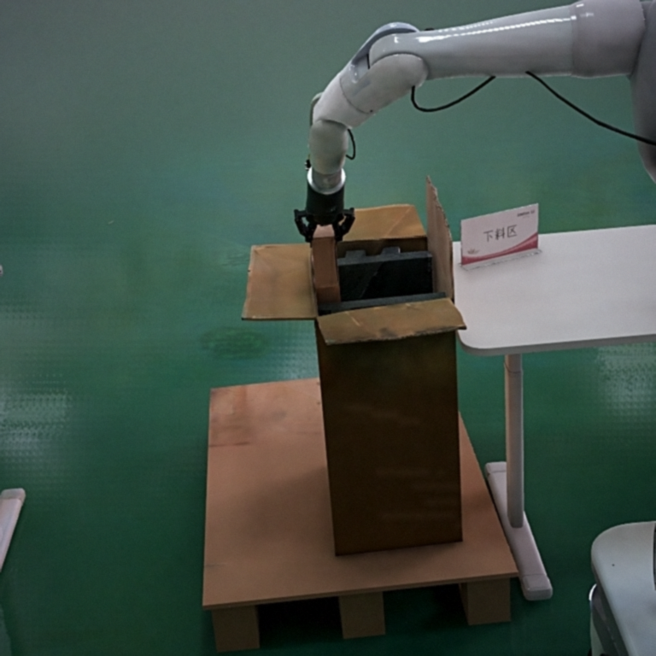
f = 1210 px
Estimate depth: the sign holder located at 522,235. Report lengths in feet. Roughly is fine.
~9 feet
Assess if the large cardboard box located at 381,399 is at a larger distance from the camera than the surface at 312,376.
no
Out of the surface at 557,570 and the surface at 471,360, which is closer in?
the surface at 557,570
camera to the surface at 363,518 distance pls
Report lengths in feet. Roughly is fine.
~8 feet
